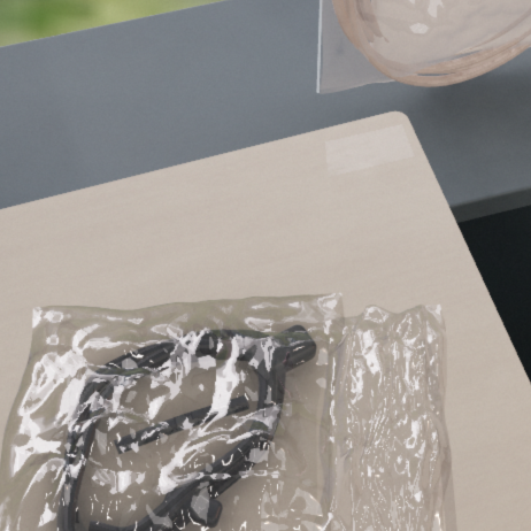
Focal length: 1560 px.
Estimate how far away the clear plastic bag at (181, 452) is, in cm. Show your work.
Physical size ≈ 22.9 cm
Endpoints: (0, 463), (449, 438)
Size in pixels = √((449 − 0)² + (463 − 438)²) = 450 px
Depth = focal length × physical size / size in pixels = 1560 × 22.9 / 450 = 79.4 cm
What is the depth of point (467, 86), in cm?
135.0
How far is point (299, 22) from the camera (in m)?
1.370
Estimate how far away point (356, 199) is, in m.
0.894
